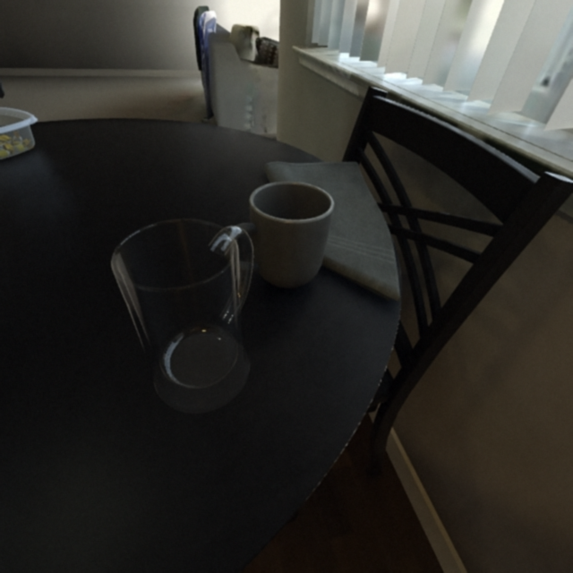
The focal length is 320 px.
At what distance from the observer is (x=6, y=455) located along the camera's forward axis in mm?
246

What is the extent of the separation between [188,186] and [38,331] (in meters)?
0.358

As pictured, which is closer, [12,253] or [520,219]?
[520,219]

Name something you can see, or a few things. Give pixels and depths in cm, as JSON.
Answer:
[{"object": "chair", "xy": [449, 150], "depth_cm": 49.9}, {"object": "gray mug", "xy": [300, 213], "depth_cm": 40.3}, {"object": "clear glass mug", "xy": [200, 350], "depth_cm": 22.8}]

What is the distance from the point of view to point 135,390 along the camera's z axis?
0.951 feet

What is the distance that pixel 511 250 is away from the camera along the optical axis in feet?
1.268

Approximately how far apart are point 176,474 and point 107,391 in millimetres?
102

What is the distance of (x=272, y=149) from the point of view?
0.761m

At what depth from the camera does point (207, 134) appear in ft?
2.671

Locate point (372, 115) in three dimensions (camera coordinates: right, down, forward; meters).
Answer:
(0.174, -0.349, 0.652)

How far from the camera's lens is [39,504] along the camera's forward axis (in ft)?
0.734

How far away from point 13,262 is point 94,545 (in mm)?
363

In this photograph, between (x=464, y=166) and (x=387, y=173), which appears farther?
(x=387, y=173)

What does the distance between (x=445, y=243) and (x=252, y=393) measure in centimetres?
38.0

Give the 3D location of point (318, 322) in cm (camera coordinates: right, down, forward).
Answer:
(3.6, 4.1, 36.2)

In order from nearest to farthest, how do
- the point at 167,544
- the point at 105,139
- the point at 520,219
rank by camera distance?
1. the point at 167,544
2. the point at 520,219
3. the point at 105,139

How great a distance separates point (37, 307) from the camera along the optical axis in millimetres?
358

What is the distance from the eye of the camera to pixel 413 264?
58.3 centimetres
